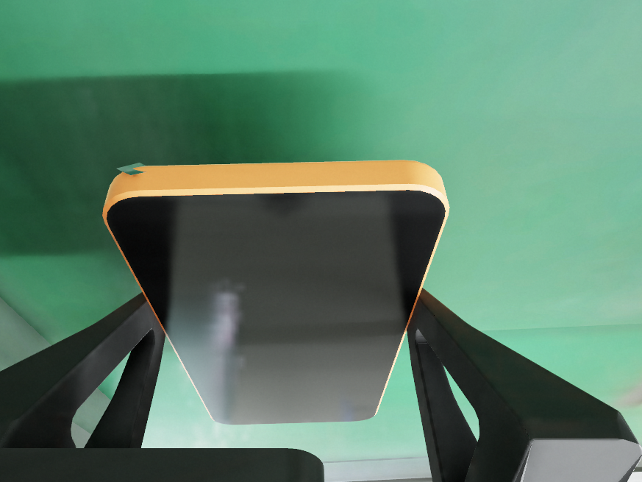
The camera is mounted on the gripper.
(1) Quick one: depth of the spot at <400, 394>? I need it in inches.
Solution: I'd estimate 13.6 in.
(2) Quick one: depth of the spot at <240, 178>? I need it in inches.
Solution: I'd estimate 4.1 in.
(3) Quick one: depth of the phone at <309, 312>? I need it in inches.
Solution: I'd estimate 5.8 in.
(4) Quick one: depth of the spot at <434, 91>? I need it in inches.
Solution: I'd estimate 5.4 in.
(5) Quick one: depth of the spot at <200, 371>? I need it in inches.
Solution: I'd estimate 7.1 in.
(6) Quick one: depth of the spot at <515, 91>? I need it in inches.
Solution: I'd estimate 5.4 in.
